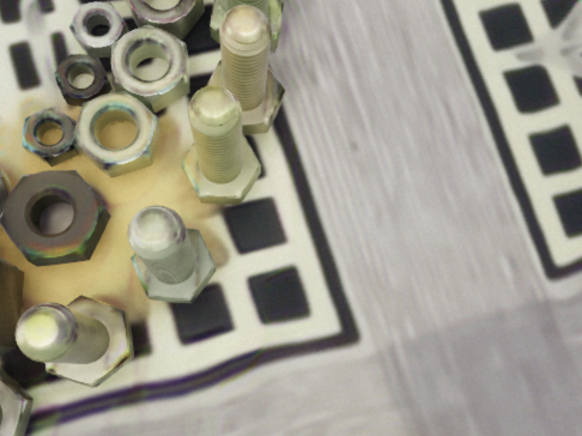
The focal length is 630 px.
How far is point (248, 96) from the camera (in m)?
0.155
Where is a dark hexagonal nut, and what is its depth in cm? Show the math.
Location: (52, 182)
Edges: (21, 176), (87, 260)
Apparent span = √((87 - 21)² + (260 - 176)²) = 107 px
Actual span ≈ 2.5 cm
Depth = focal length · actual span / apparent span = 630 · 2.5 / 107 = 14.7 cm
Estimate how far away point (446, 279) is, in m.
0.172
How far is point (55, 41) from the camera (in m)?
0.171
